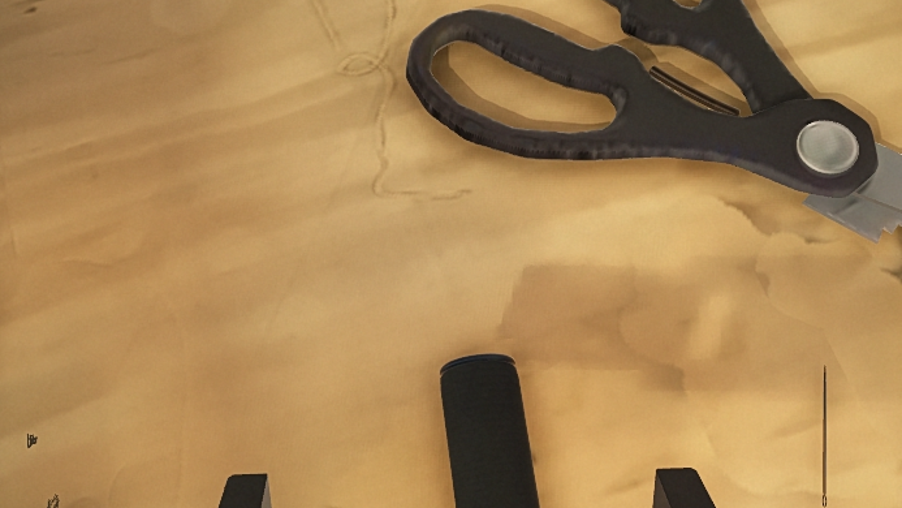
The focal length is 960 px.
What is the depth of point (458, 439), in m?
0.23
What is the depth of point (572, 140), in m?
0.27
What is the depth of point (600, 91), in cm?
28.0
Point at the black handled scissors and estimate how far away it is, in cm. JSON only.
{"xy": [780, 107], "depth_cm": 27.1}
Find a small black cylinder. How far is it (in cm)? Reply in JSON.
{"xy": [487, 383], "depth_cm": 23.5}
